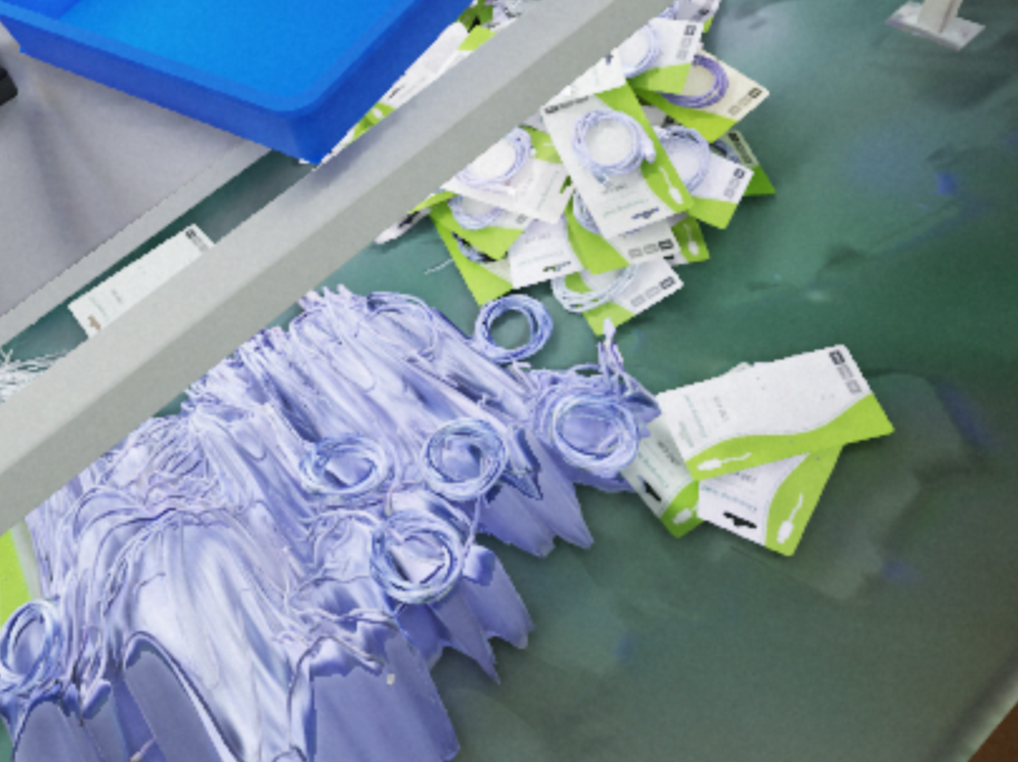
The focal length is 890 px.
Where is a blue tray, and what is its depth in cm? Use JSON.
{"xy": [202, 6], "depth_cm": 60.9}
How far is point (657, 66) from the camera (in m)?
0.980
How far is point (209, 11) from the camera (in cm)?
60.4
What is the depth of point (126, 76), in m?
0.551
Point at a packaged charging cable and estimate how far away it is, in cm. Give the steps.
Position in the image: (604, 147)
Edge pixels: (573, 181), (658, 136)
Size in pixels = √((658 - 573)² + (181 - 136)²) = 96 px
Actual size ≈ 10.4 cm
Depth = focal length · actual size / size in pixels = 890 · 10.4 / 96 = 96.4 cm
